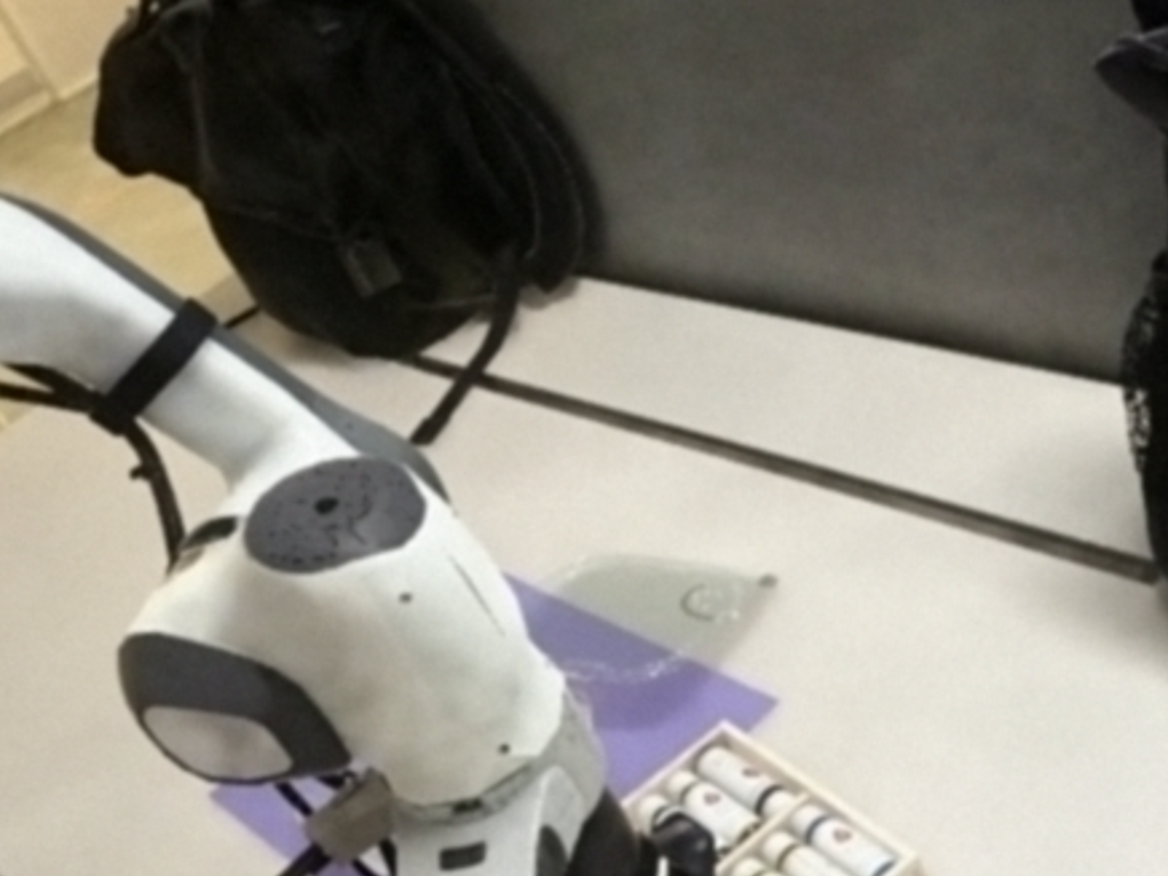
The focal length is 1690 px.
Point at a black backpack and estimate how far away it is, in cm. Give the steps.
Location: (376, 239)
Edges: (129, 8), (511, 319)
Apparent size = √((511 − 129)² + (319 − 8)²) = 493 px
Actual size ≈ 44.2 cm
Distance = focal length × actual size / apparent size = 1690 × 44.2 / 493 = 151.5 cm
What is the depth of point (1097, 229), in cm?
114.0
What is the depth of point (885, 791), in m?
0.971
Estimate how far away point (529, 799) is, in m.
0.703
